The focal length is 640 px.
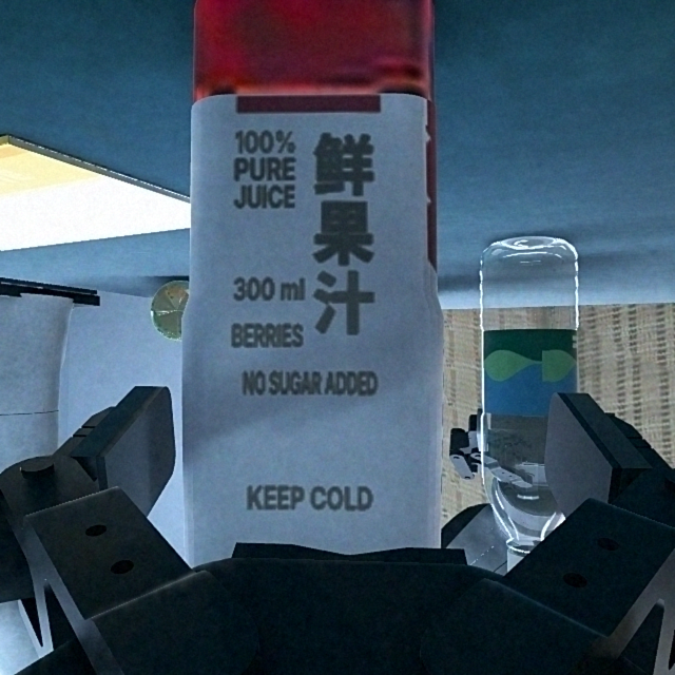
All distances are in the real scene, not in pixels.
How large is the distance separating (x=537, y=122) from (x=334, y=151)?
0.12 meters

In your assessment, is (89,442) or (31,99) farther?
(31,99)

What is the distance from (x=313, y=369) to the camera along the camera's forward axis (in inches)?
5.33

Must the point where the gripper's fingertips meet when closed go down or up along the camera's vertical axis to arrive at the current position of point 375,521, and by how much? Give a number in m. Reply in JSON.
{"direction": "down", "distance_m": 0.019}

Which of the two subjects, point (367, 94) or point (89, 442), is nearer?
point (89, 442)

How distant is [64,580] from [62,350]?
80.4 centimetres

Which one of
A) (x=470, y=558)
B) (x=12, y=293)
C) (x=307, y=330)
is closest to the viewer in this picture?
(x=307, y=330)

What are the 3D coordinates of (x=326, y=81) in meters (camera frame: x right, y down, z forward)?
(-0.002, -0.056, 0.140)

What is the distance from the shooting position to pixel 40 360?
76.5cm

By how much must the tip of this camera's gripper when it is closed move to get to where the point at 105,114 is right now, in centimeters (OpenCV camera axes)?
(-8.5, -9.6, 7.0)

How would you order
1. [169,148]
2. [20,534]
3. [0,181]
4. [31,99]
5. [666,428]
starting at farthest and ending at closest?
[666,428] → [0,181] → [169,148] → [31,99] → [20,534]

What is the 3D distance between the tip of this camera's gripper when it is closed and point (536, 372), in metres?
0.29

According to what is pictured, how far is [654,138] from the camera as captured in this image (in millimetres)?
246

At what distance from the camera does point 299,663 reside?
2.61 inches

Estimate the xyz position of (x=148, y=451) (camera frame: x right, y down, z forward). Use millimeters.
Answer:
(-39, 23, 132)

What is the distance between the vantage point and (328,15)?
0.14m

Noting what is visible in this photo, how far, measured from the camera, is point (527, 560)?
0.240 ft

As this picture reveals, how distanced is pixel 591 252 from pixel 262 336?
42.7 cm

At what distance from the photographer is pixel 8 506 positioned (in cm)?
9.4

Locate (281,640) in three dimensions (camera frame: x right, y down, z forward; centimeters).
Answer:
(-0.6, 3.3, 7.0)

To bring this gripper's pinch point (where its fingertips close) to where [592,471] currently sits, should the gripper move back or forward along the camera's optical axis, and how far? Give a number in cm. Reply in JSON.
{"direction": "back", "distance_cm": 3.7}

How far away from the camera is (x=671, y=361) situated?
100.4cm

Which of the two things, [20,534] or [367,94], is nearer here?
[20,534]

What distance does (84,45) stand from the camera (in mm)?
175

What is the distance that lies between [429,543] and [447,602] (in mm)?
63

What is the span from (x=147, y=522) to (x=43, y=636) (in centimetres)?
2.6

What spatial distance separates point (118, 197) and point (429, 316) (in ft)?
0.76
